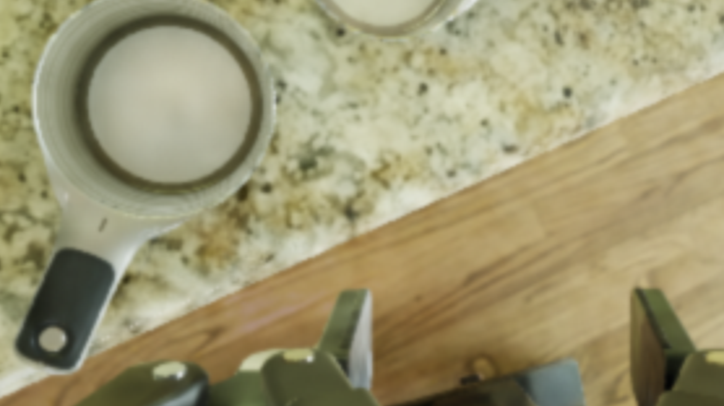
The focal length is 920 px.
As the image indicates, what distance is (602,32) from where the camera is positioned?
0.411 m

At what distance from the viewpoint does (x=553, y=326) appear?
1.369m

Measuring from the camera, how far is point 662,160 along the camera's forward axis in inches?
53.41

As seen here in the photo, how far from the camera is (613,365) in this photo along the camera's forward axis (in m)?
1.383

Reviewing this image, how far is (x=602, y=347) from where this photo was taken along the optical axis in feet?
4.524

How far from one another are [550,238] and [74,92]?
1046 millimetres

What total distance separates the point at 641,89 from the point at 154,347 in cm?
103.0

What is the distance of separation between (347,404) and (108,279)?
0.252m

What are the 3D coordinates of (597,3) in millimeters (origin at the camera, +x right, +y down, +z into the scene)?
(108, -91, 410)

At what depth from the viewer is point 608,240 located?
4.471 ft

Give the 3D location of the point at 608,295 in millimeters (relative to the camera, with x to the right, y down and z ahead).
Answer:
(374, 141, 1371)

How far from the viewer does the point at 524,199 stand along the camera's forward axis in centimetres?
134.6

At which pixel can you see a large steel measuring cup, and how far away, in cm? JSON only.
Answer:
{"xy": [162, 84], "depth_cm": 39.7}

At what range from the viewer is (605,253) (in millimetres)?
1364
